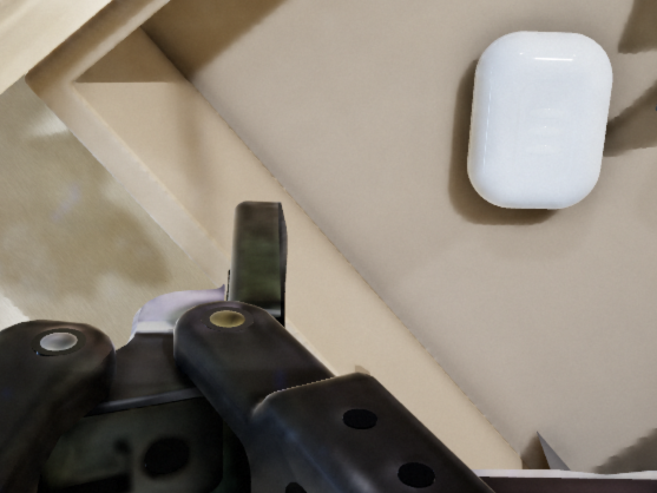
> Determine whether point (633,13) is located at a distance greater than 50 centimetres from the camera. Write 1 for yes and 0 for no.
0
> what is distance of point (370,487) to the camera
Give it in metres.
Approximately 0.090 metres.
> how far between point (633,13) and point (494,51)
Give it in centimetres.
About 5.1 centimetres.
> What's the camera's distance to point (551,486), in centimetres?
Around 10.2 centimetres.
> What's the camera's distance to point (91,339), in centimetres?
11.9 centimetres or so.
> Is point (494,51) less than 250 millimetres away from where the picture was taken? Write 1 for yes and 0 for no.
0
